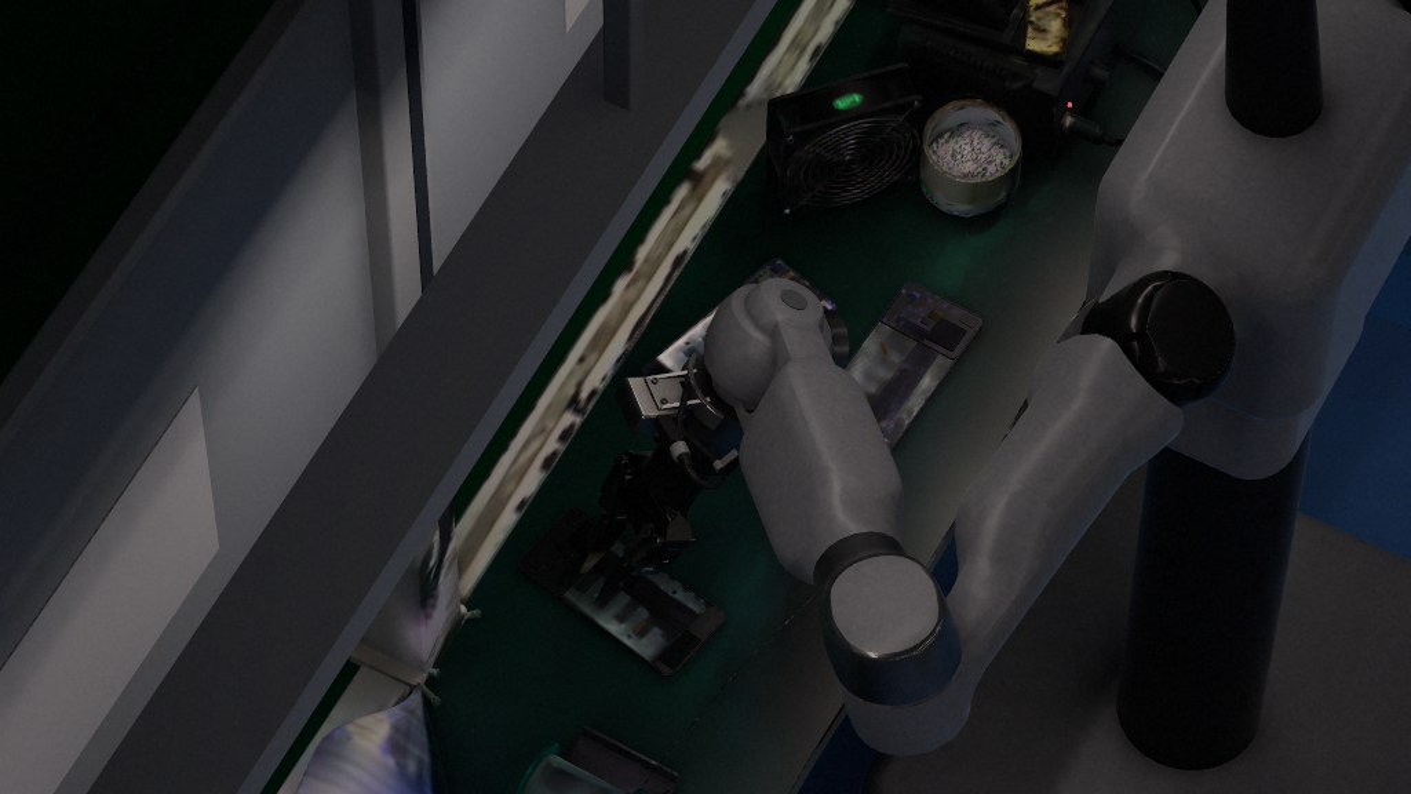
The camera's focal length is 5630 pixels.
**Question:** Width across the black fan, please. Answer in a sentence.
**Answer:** The real width of the black fan is about 14 centimeters.

